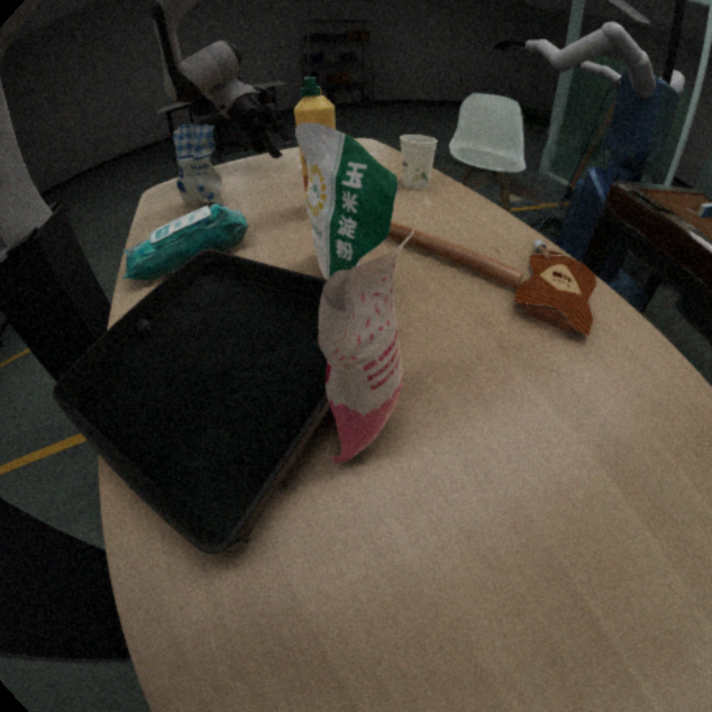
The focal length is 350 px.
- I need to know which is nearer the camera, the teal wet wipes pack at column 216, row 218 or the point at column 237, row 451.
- The point at column 237, row 451.
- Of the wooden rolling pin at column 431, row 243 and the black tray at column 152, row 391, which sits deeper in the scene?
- The wooden rolling pin.
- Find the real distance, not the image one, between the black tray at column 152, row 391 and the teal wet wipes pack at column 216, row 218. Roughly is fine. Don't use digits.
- Twenty-eight centimetres.
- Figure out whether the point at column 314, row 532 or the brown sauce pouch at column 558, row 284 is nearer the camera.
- The point at column 314, row 532.
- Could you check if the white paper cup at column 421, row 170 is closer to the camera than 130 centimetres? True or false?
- True.
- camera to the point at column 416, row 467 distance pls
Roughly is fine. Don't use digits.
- Twenty-seven centimetres.
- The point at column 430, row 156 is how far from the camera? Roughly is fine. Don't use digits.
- Fifty-eight centimetres.
